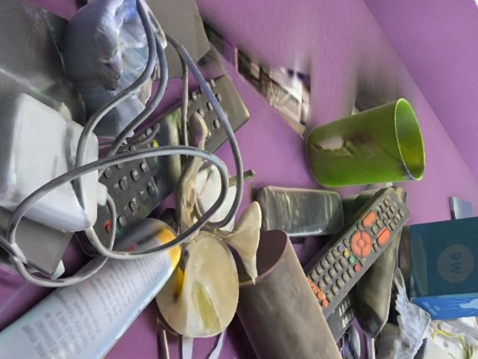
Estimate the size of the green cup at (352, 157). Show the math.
Actual size: about 11.1 cm
Edges: (311, 171), (421, 135)
Apparent size = sqrt((421 - 311)^2 + (171 - 135)^2) = 116 px
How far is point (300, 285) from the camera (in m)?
0.444
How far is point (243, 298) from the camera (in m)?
0.427
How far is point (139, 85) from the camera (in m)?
0.294
